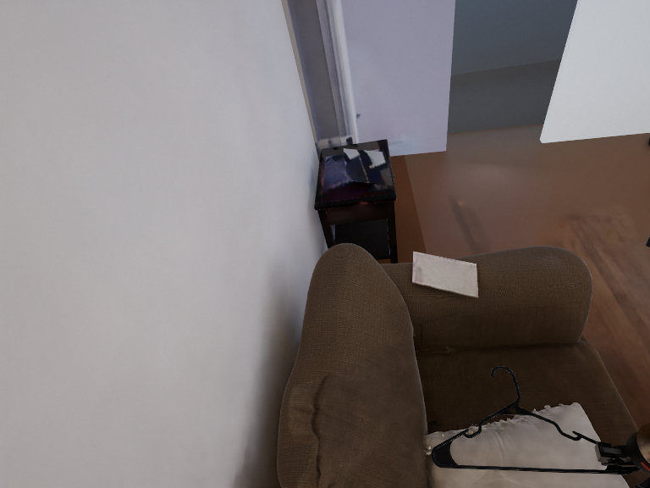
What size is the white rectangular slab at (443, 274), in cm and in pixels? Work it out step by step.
Physical size ≈ 19.5 cm
Edge pixels: (413, 268), (477, 281)
Apparent size = √((477 - 413)² + (281 - 268)²) = 65 px
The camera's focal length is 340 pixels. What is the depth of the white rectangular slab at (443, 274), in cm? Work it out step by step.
Distance = focal length · physical size / apparent size = 340 · 19.5 / 65 = 102.0 cm
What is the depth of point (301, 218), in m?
1.591
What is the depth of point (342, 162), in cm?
193.6
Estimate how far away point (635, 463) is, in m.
0.627
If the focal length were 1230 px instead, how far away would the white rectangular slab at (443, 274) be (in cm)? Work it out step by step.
Distance = focal length · physical size / apparent size = 1230 · 19.5 / 65 = 369.0 cm
